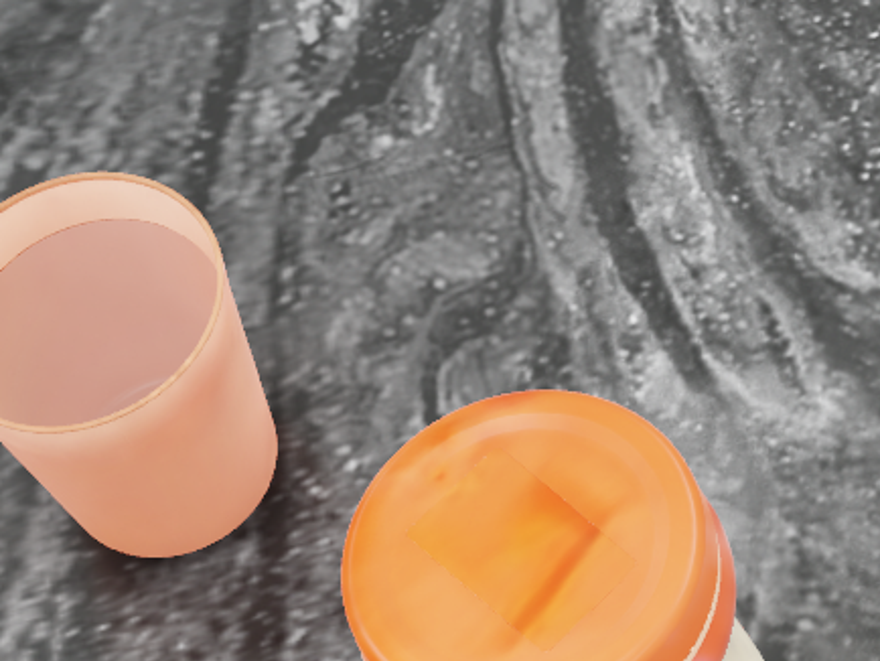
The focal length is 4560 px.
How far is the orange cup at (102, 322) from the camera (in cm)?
116.6
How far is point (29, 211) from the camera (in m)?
1.133
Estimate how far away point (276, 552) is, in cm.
116.8
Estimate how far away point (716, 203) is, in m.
1.202
